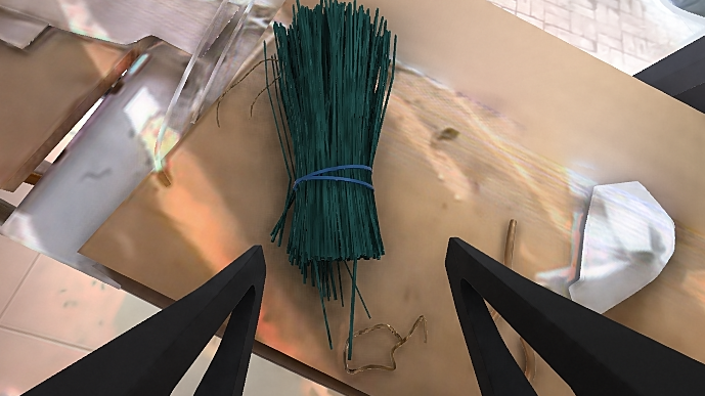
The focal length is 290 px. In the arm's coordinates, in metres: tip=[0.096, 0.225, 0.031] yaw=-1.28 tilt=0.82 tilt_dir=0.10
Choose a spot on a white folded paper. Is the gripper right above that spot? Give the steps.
White folded paper: pixel (620, 227)
Spot straight below the gripper: (345, 255)
Offset right in the image ≈ 0.177 m
Offset up in the image ≈ 0.016 m
Image right, in the arm's axes = (cos(yaw), sin(yaw)) = (cos(-1.28), sin(-1.28)) = (0.287, -0.958)
Image up, in the arm's axes = (-sin(yaw), cos(yaw)) = (0.958, 0.287)
Move = offset right × image right + offset up × image up = 0.177 × (0.287, -0.958) + 0.016 × (0.958, 0.287) = (0.066, -0.165) m
Target = tip + move = (0.096, 0.225) + (0.066, -0.165) = (0.162, 0.060) m
Length of the move = √(0.066² + (-0.165)²) = 0.178 m
Lined up (within 0.02 m)? 0.178 ≥ 0.02, so no
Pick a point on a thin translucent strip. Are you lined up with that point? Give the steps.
Thin translucent strip: pixel (191, 62)
Spot straight below the gripper: (345, 255)
Offset right in the image ≈ -0.087 m
Offset up in the image ≈ 0.115 m
Image right, in the arm's axes = (cos(yaw), sin(yaw)) = (cos(-1.28), sin(-1.28)) = (0.287, -0.958)
Image up, in the arm's axes = (-sin(yaw), cos(yaw)) = (0.958, 0.287)
Move = offset right × image right + offset up × image up = -0.087 × (0.287, -0.958) + 0.115 × (0.958, 0.287) = (0.085, 0.116) m
Target = tip + move = (0.096, 0.225) + (0.085, 0.116) = (0.181, 0.341) m
Length of the move = √(0.085² + 0.116²) = 0.144 m
Lined up (within 0.02 m)? 0.144 ≥ 0.02, so no
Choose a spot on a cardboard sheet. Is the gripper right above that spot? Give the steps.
Cardboard sheet: pixel (3, 141)
Spot straight below the gripper: (345, 255)
Offset right in the image ≈ -0.180 m
Offset up in the image ≈ 0.062 m
Image right, in the arm's axes = (cos(yaw), sin(yaw)) = (cos(-1.28), sin(-1.28)) = (0.287, -0.958)
Image up, in the arm's axes = (-sin(yaw), cos(yaw)) = (0.958, 0.287)
Move = offset right × image right + offset up × image up = -0.180 × (0.287, -0.958) + 0.062 × (0.958, 0.287) = (0.008, 0.190) m
Target = tip + move = (0.096, 0.225) + (0.008, 0.190) = (0.104, 0.415) m
Length of the move = √(0.008² + 0.190²) = 0.190 m
Lined up (within 0.02 m)? 0.190 ≥ 0.02, so no
